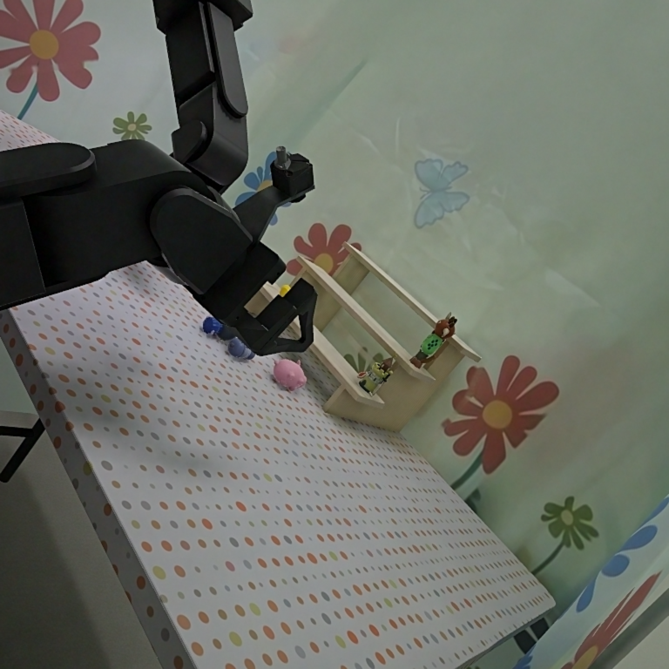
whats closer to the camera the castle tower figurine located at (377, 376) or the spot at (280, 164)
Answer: The spot at (280, 164) is in front.
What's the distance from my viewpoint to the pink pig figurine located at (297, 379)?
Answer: It's about 76.9 centimeters away.
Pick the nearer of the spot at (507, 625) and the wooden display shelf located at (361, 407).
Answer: It looks like the spot at (507, 625) is nearer.
